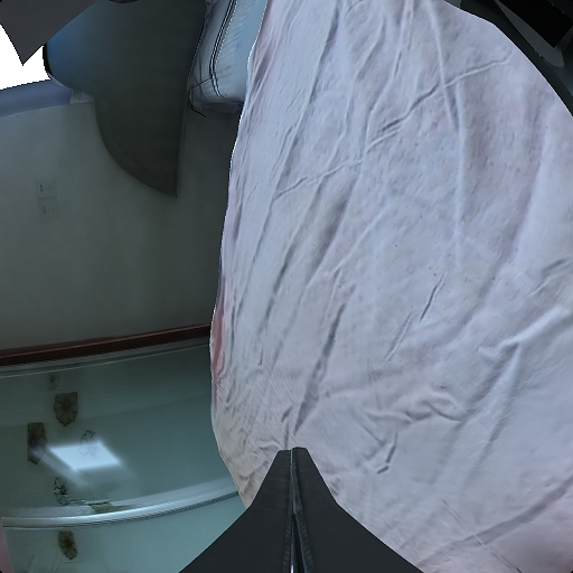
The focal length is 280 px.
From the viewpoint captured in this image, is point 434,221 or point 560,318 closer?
point 560,318

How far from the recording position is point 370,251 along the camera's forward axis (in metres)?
0.175

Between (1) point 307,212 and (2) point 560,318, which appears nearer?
(2) point 560,318

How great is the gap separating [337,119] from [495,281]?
157 mm

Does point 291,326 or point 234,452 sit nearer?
point 291,326

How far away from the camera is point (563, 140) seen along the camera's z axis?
0.061 metres

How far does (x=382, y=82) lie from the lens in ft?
0.445

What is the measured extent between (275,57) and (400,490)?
0.420 meters

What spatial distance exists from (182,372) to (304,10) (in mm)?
1411

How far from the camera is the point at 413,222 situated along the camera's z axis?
14.1 cm

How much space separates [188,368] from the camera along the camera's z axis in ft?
4.282

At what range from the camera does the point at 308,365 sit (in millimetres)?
245

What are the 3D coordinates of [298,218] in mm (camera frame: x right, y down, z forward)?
(10, -59, 239)

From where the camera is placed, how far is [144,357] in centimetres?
128.8

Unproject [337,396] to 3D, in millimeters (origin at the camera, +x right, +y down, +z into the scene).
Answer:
(42, 91, 214)

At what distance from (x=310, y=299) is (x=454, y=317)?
0.128m

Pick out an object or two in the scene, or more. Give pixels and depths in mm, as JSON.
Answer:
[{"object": "dark grey slab", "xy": [210, 37], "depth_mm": 519}]

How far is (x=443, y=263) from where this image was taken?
12.8 cm
